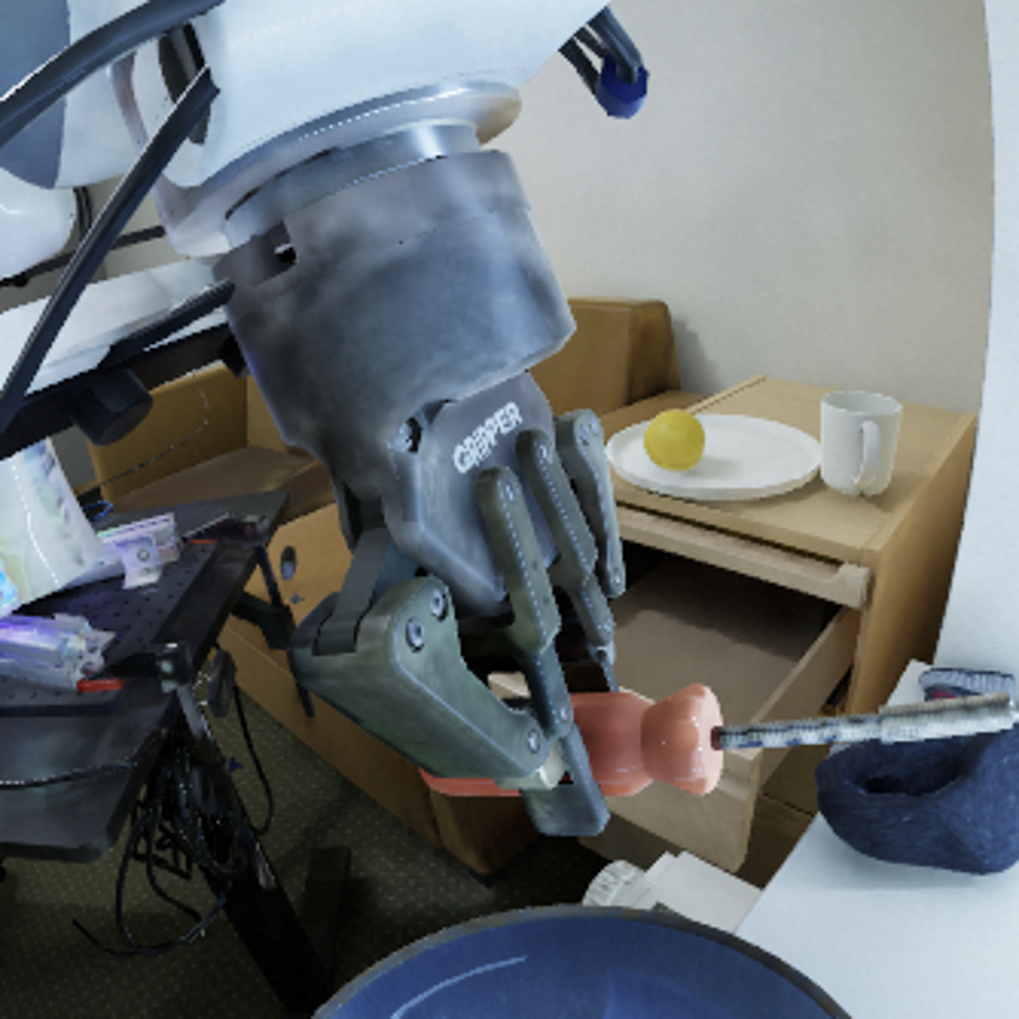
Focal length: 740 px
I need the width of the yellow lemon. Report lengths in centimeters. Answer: 6.8 centimeters.
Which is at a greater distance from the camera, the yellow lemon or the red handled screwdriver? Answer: The yellow lemon.
